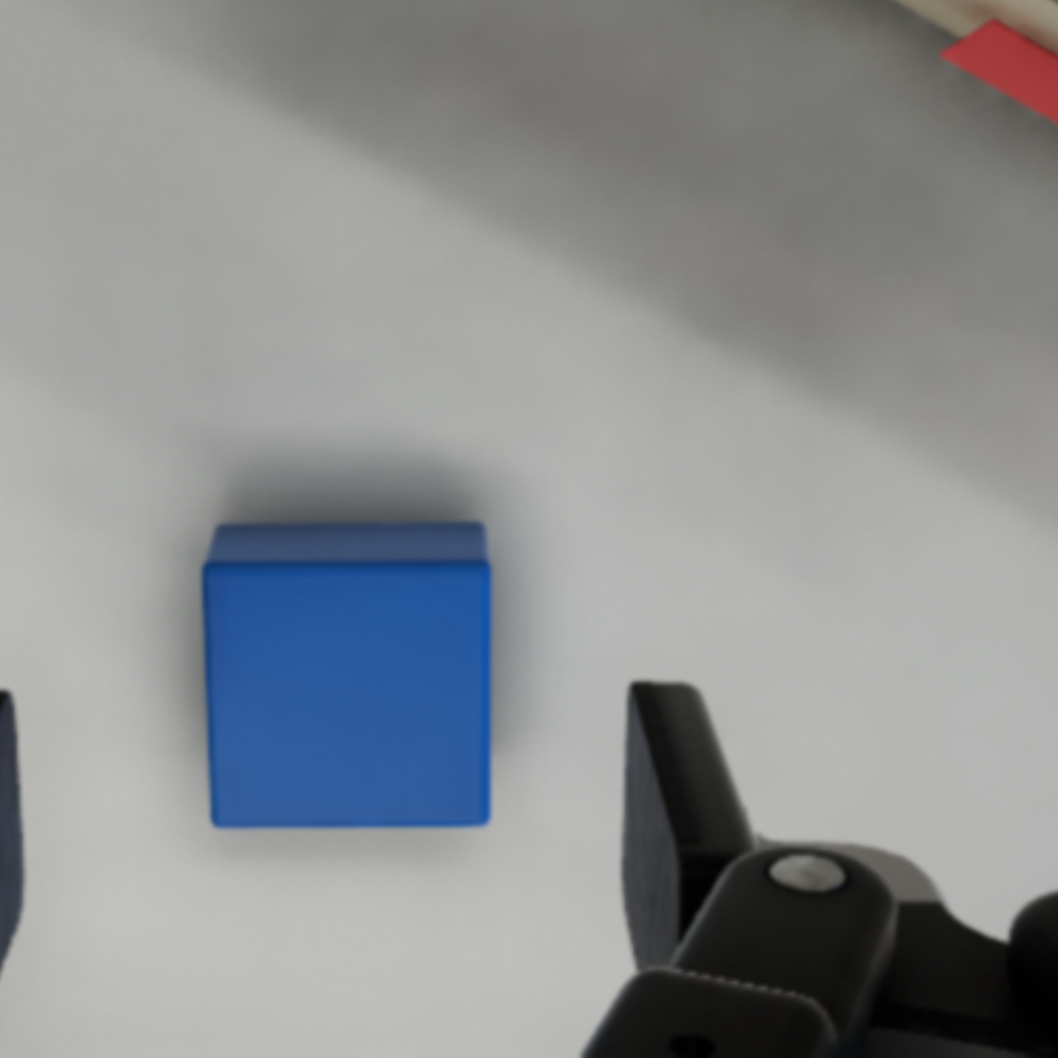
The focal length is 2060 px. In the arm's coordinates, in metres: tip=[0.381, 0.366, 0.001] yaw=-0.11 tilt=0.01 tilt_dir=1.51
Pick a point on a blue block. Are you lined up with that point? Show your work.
Blue block: pixel (392, 623)
Going straight down, the gripper lands at: (332, 681)
Gap right in the picture ≈ 0.006 m
Gap up in the picture ≈ 0.007 m
Picture right, in the arm's axes = (cos(yaw), sin(yaw)) = (cos(-0.11), sin(-0.11)) = (0.994, -0.110)
Picture up, in the arm's axes = (-sin(yaw), cos(yaw)) = (0.110, 0.994)
Move = gap right * picture right + gap up * picture up = 0.006 * (0.994, -0.110) + 0.007 * (0.110, 0.994) = (0.007, 0.006) m
Goal = tip + move = (0.381, 0.366) + (0.007, 0.006) = (0.388, 0.372) m
Length of the move = sqrt(0.007^2 + 0.006^2) = 0.009 m
Lined up (within 0.02 m)? 0.009 < 0.02, so yes
